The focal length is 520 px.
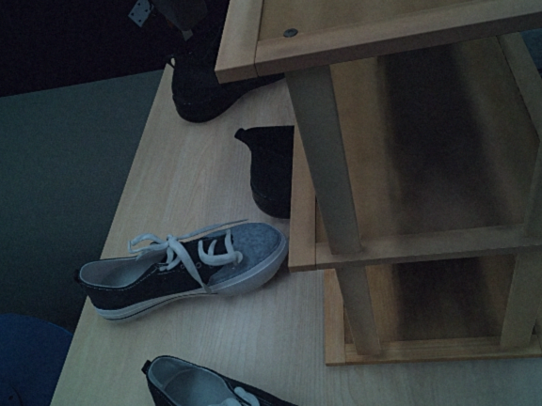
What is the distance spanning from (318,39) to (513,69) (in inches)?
12.11

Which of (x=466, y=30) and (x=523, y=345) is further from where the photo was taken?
(x=523, y=345)

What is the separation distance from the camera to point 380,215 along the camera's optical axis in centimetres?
42.0

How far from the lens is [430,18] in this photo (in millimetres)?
254

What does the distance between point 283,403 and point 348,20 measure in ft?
1.163

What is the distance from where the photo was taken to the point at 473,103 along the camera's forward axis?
1.570 ft

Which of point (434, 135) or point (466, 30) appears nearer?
point (466, 30)

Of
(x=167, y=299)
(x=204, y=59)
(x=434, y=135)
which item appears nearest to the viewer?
(x=434, y=135)

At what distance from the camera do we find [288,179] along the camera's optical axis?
0.627 metres

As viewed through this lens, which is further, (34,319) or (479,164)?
(34,319)

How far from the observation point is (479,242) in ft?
1.244

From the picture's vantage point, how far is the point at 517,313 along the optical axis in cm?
45.2

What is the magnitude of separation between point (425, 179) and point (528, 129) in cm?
9.9

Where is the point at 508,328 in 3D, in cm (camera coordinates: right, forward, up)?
(21.3, 47.3, -11.3)

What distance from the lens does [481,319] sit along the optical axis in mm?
533

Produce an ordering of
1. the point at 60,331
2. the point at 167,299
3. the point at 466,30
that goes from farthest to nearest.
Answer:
the point at 60,331, the point at 167,299, the point at 466,30

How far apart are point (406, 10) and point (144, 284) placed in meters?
0.440

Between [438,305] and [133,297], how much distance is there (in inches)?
13.47

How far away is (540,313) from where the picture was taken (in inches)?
20.47

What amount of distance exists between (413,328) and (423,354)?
1.23 inches

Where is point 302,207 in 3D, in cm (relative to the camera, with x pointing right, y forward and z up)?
(2.7, 44.2, -0.4)

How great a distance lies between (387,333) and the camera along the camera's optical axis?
0.547 meters

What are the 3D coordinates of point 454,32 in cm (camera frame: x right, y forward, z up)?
(8.6, 24.7, 8.0)
